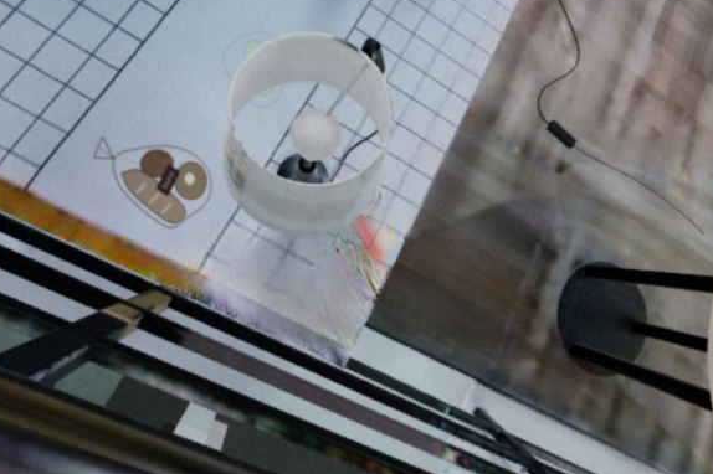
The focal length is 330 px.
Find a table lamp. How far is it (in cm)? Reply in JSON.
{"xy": [290, 191], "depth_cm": 29.4}
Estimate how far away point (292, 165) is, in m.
0.596
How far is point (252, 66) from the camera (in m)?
0.315
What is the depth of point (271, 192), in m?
0.310
